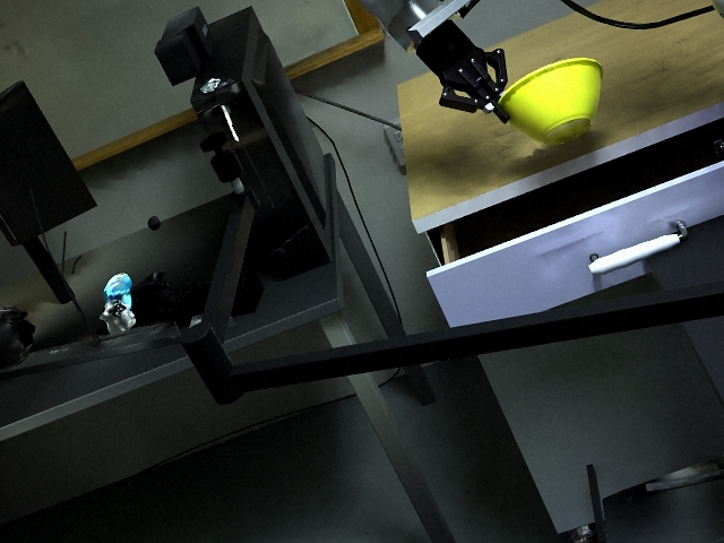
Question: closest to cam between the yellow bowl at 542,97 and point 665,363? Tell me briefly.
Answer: The nearer one is the yellow bowl at 542,97.

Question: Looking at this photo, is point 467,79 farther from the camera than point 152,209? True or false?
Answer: False.

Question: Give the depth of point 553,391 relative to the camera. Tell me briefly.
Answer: Depth: 2.1 metres.

